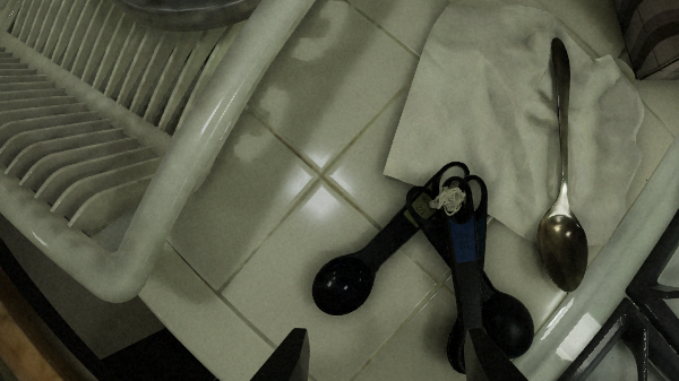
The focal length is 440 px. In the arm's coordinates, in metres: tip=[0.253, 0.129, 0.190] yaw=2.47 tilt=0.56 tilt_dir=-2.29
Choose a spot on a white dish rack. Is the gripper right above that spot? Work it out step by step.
White dish rack: pixel (57, 132)
Going straight down, the gripper lands at: (375, 281)
Error right in the image ≈ -0.210 m
Error up in the image ≈ 0.096 m
Image right, in the arm's axes = (cos(yaw), sin(yaw)) = (cos(2.47), sin(2.47)) = (-0.783, 0.622)
Image up, in the arm's axes = (-sin(yaw), cos(yaw)) = (-0.622, -0.783)
Move = error right · image right + error up · image up = -0.210 · (-0.783, 0.622) + 0.096 · (-0.622, -0.783) = (0.105, -0.206) m
Goal = tip + move = (0.253, 0.129) + (0.105, -0.206) = (0.358, -0.077) m
Distance to move = √(0.105² + (-0.206)²) = 0.231 m
Lined up (within 0.02 m)? 0.231 ≥ 0.02, so no
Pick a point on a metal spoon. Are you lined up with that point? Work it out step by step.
Metal spoon: pixel (553, 237)
Going straight down, the gripper lands at: (375, 281)
Error right in the image ≈ 0.127 m
Error up in the image ≈ 0.030 m
Image right, in the arm's axes = (cos(yaw), sin(yaw)) = (cos(2.47), sin(2.47)) = (-0.783, 0.622)
Image up, in the arm's axes = (-sin(yaw), cos(yaw)) = (-0.622, -0.783)
Move = error right · image right + error up · image up = 0.127 · (-0.783, 0.622) + 0.030 · (-0.622, -0.783) = (-0.118, 0.056) m
Goal = tip + move = (0.253, 0.129) + (-0.118, 0.056) = (0.135, 0.185) m
Distance to move = √((-0.118)² + 0.056²) = 0.131 m
Lined up (within 0.02 m)? 0.131 ≥ 0.02, so no
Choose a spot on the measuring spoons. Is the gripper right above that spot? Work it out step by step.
Measuring spoons: pixel (465, 257)
Going straight down, the gripper lands at: (375, 281)
Error right in the image ≈ 0.056 m
Error up in the image ≈ 0.018 m
Image right, in the arm's axes = (cos(yaw), sin(yaw)) = (cos(2.47), sin(2.47)) = (-0.783, 0.622)
Image up, in the arm's axes = (-sin(yaw), cos(yaw)) = (-0.622, -0.783)
Move = error right · image right + error up · image up = 0.056 · (-0.783, 0.622) + 0.018 · (-0.622, -0.783) = (-0.055, 0.021) m
Goal = tip + move = (0.253, 0.129) + (-0.055, 0.021) = (0.198, 0.150) m
Distance to move = √((-0.055)² + 0.021²) = 0.059 m
Lined up (within 0.02 m)? 0.059 ≥ 0.02, so no
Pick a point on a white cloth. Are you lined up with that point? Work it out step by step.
White cloth: pixel (495, 67)
Going straight down, the gripper lands at: (375, 281)
Error right in the image ≈ 0.086 m
Error up in the image ≈ 0.152 m
Image right, in the arm's axes = (cos(yaw), sin(yaw)) = (cos(2.47), sin(2.47)) = (-0.783, 0.622)
Image up, in the arm's axes = (-sin(yaw), cos(yaw)) = (-0.622, -0.783)
Move = error right · image right + error up · image up = 0.086 · (-0.783, 0.622) + 0.152 · (-0.622, -0.783) = (-0.162, -0.066) m
Goal = tip + move = (0.253, 0.129) + (-0.162, -0.066) = (0.091, 0.063) m
Distance to move = √((-0.162)² + (-0.066)²) = 0.175 m
Lined up (within 0.02 m)? 0.175 ≥ 0.02, so no
